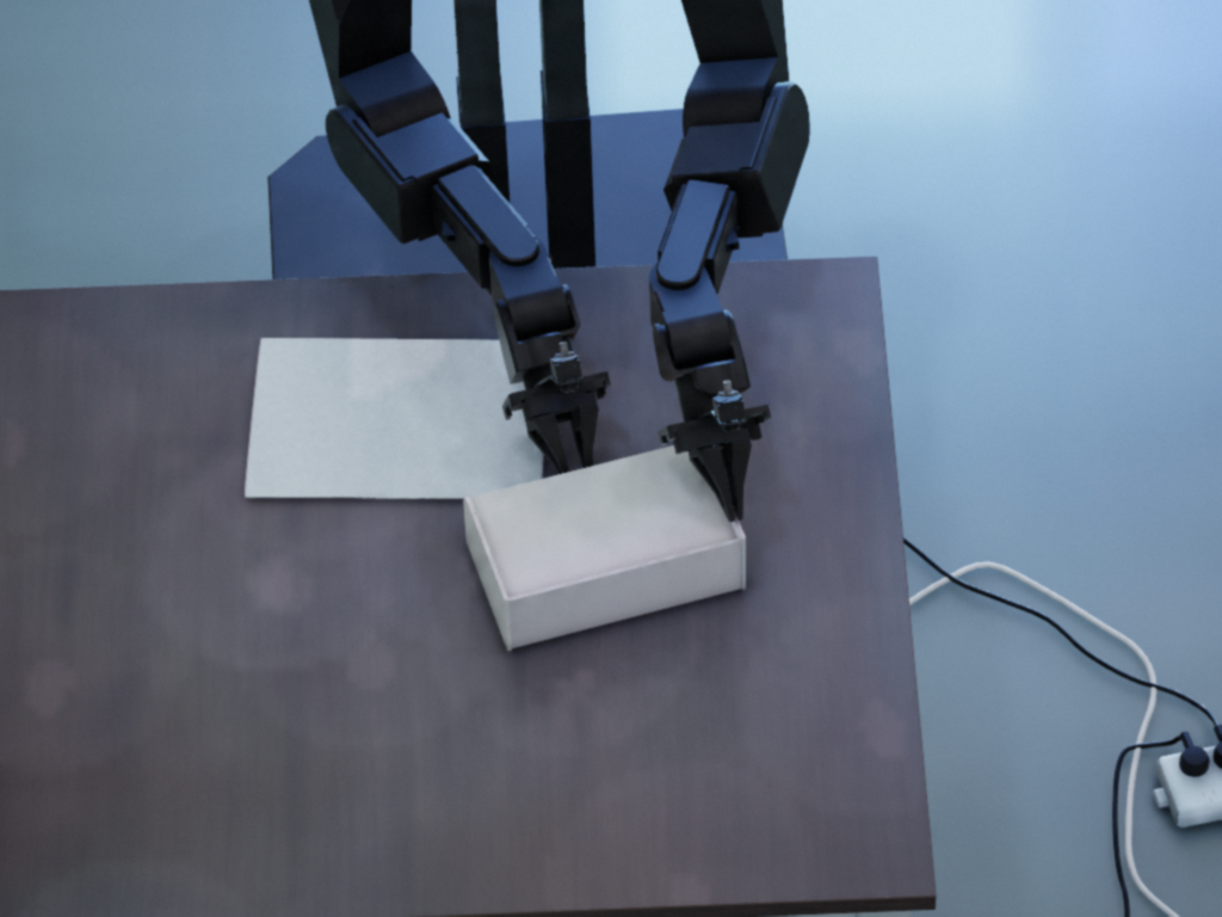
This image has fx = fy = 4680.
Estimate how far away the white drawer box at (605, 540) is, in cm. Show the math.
True size ~ 15.6 cm
Edges: (587, 467), (626, 618)
Size in the image = sqrt((626 - 587)**2 + (618 - 467)**2) = 156 px
Distance from the camera = focal length * true size / size in the image = 4680 * 15.6 / 156 = 468.0 cm
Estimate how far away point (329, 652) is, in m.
4.52
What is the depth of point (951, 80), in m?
6.03
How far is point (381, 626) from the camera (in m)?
4.54
